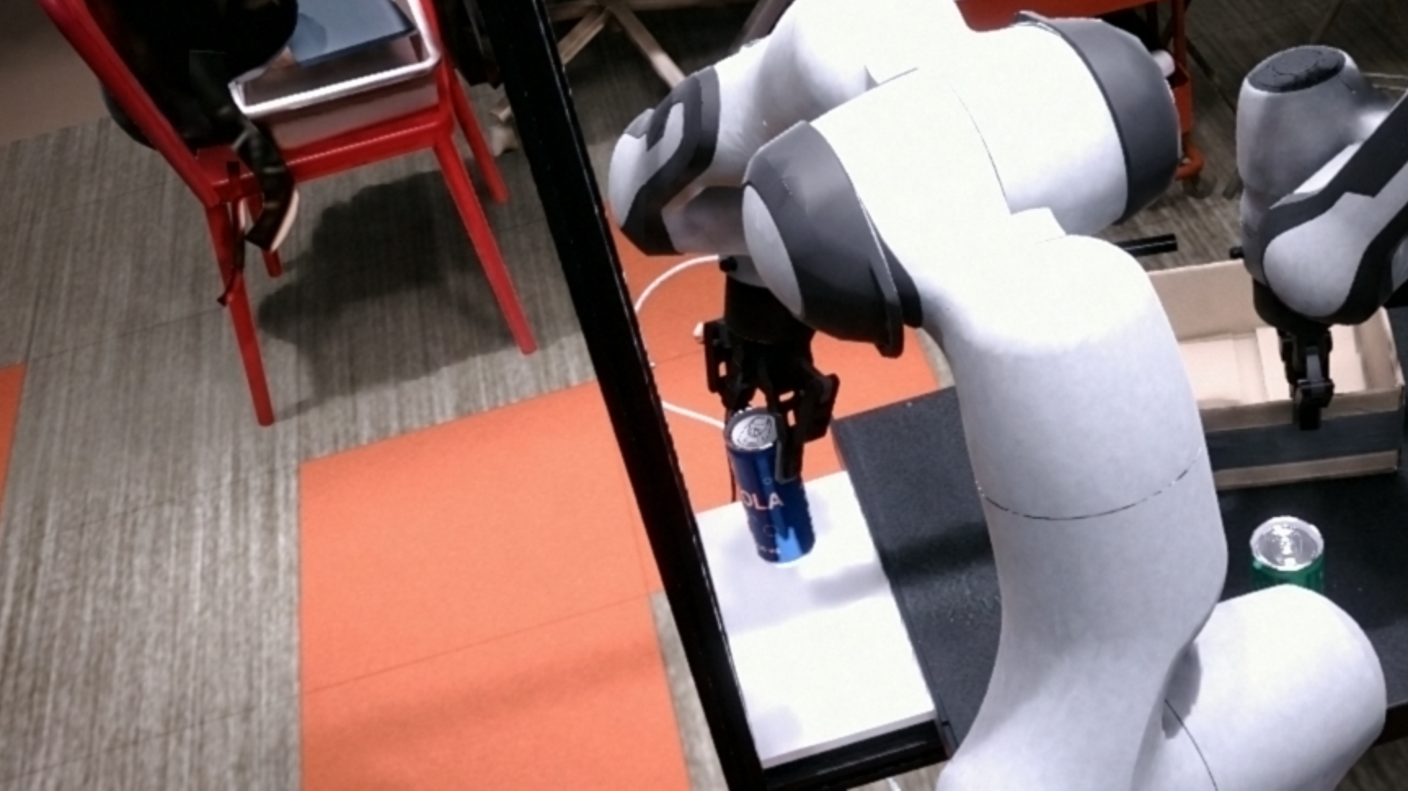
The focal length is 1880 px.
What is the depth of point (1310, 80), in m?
1.32
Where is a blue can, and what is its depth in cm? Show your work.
Pixel: (793, 530)
Edges: (748, 408), (793, 565)
Span in pixels = sqrt((793 - 748)^2 + (565 - 408)^2) = 163 px
Real span ≈ 13.9 cm
Distance from the camera = focal length * real span / span in pixels = 1880 * 13.9 / 163 = 160.3 cm
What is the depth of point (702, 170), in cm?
111.4
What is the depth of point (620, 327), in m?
1.21
